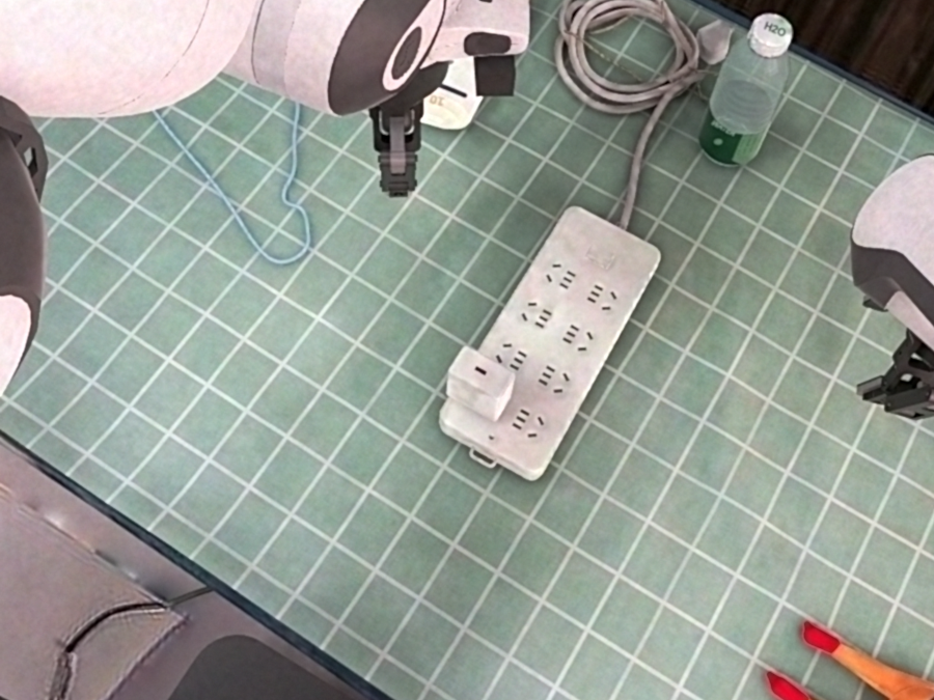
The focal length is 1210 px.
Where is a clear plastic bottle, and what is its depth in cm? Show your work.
Location: (743, 84)
Edges: (712, 91), (774, 114)
Size in pixels = √((774 − 712)² + (114 − 91)²) = 66 px
Real size ≈ 5.6 cm
Depth = focal length × real size / size in pixels = 1210 × 5.6 / 66 = 102.7 cm
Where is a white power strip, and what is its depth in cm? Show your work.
Location: (577, 327)
Edges: (479, 462), (616, 223)
Size in pixels = √((616 − 479)² + (462 − 223)²) = 275 px
Real size ≈ 23.1 cm
Depth = focal length × real size / size in pixels = 1210 × 23.1 / 275 = 101.6 cm
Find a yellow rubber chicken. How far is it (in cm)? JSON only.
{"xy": [909, 695], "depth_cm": 83.9}
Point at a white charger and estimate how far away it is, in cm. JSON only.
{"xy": [474, 379], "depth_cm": 88.8}
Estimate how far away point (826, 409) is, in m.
0.988
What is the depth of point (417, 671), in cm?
86.0
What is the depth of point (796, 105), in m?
1.138
